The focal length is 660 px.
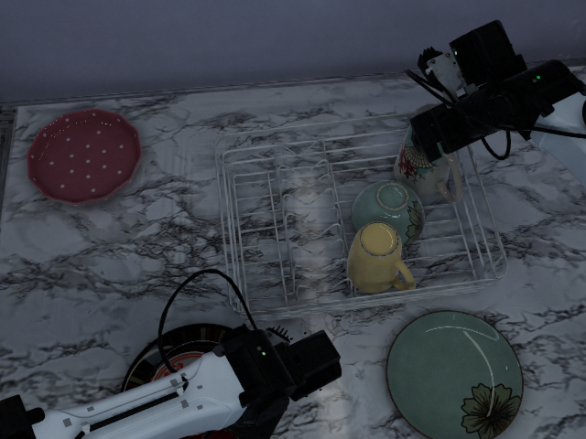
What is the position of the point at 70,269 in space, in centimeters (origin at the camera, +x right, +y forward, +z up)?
(-35.8, 107.7, -8.1)

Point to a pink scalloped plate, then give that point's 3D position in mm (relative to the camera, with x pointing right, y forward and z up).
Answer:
(86, 167), at (-360, 1163, 90)

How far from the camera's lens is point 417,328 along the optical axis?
0.997 meters

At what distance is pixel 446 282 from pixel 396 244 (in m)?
0.164

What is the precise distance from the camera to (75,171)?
3.804 ft

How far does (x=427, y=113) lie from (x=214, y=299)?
43.6 cm

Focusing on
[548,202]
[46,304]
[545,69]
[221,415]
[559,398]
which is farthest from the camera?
[548,202]

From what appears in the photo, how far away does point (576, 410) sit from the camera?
953 millimetres

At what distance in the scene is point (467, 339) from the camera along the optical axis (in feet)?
3.272

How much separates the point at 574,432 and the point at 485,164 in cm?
46.7

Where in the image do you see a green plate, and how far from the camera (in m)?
(438, 398), 0.959 m

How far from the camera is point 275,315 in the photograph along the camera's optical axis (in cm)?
94.6

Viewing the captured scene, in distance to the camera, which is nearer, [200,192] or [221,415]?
[221,415]

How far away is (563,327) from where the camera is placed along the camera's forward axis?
1.013 meters

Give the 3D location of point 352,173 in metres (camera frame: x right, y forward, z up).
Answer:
(0.104, 1.155, 0.081)

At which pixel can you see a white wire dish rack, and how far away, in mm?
[282,315], 973 mm

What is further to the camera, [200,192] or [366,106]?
[366,106]

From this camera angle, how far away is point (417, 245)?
108.6 cm

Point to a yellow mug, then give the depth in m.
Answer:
(377, 274), 0.962 m

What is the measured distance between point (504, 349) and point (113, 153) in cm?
73.5

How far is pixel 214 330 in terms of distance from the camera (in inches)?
39.15
